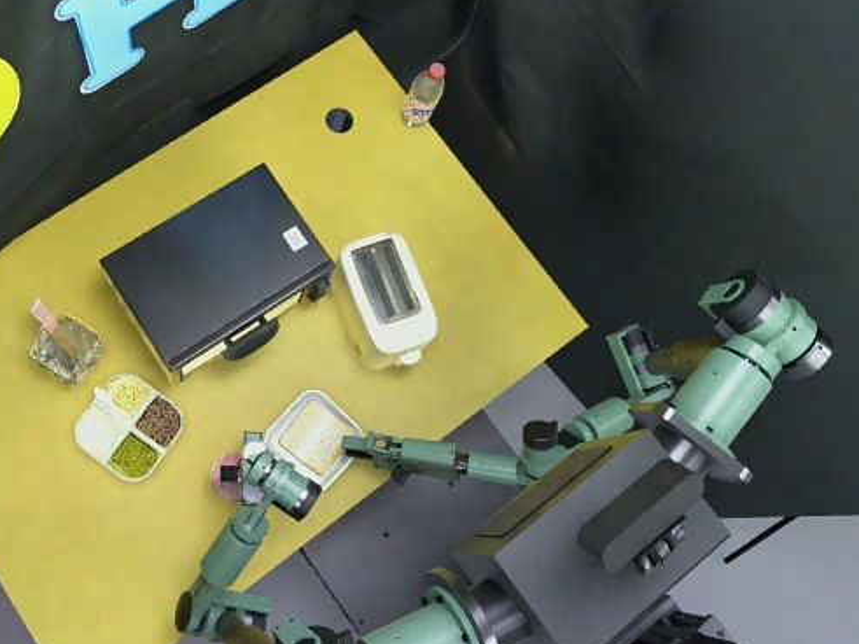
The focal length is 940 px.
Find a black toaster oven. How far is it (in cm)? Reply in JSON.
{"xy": [205, 273], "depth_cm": 166.1}
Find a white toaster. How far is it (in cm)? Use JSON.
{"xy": [377, 322], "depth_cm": 169.4}
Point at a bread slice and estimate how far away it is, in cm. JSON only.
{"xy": [324, 450], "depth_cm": 175.9}
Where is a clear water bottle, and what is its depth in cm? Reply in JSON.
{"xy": [429, 88], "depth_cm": 182.0}
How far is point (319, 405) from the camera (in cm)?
178.4
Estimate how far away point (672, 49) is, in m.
1.506
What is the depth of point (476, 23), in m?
2.172
